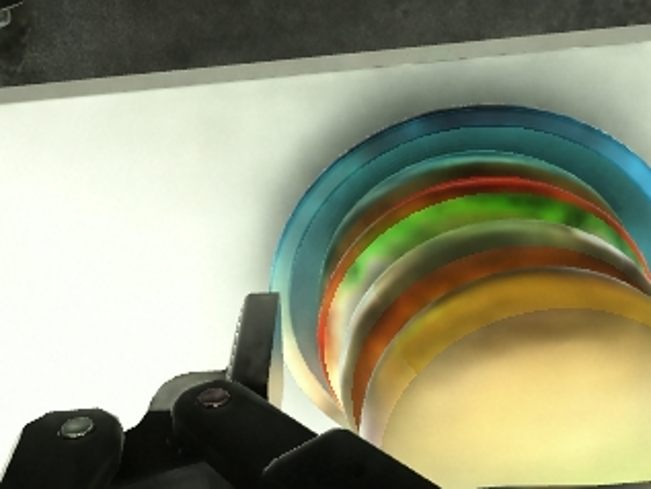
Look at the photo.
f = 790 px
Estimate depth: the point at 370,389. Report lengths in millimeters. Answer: Depth: 144 millimeters.
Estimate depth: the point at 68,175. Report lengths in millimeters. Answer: Depth: 192 millimeters.
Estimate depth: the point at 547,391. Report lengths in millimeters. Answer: Depth: 137 millimeters.
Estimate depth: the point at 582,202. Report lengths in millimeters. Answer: Depth: 163 millimeters.
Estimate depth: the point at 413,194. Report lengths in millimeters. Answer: Depth: 170 millimeters.
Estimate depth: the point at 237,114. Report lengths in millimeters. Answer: Depth: 186 millimeters.
